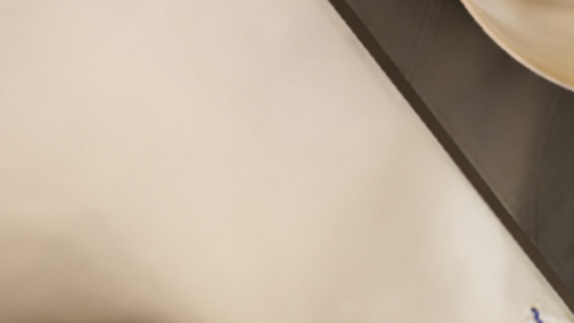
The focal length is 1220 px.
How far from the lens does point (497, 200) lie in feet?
1.360

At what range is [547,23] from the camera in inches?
14.92

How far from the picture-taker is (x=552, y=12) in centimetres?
38.4

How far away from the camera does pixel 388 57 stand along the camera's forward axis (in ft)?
1.249
